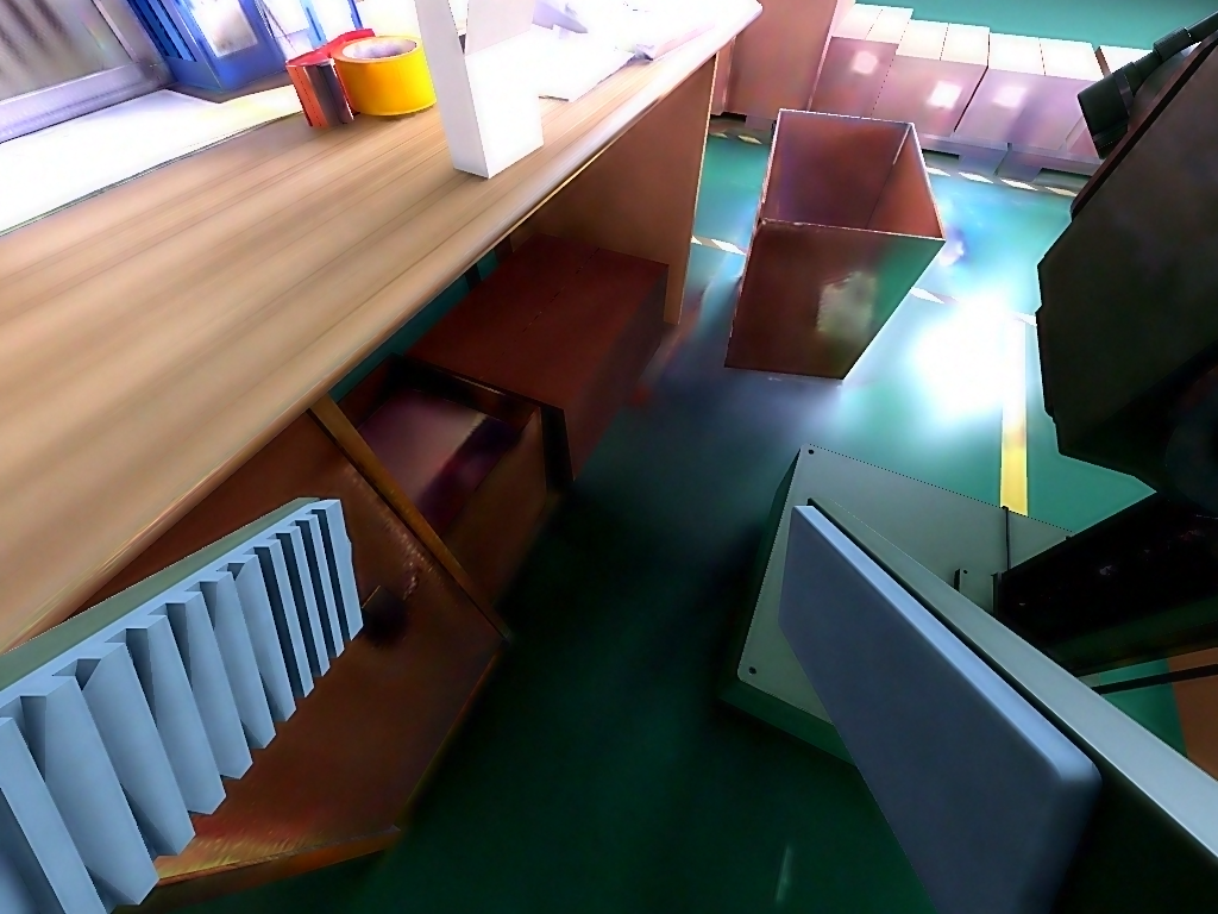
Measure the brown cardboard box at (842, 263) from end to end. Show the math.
True span ~ 74.6 cm
Edges: (819, 377), (873, 119)
Span in pixels = sqrt((873 - 819)**2 + (377 - 119)**2) = 264 px
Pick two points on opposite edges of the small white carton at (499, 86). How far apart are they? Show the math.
True span ~ 10.5 cm
Edges: (434, 90), (536, 84)
Span in pixels = sqrt((536 - 434)**2 + (90 - 84)**2) = 102 px
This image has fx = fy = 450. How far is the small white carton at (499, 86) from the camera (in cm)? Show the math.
Depth = focal length * true span / span in pixels = 450 * 10.5 / 102 = 46.3 cm
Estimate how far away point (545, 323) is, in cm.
113.9
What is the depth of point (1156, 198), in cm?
33.5
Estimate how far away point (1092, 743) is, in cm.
3.1
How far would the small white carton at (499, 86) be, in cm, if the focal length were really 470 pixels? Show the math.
Depth = focal length * true span / span in pixels = 470 * 10.5 / 102 = 48.4 cm
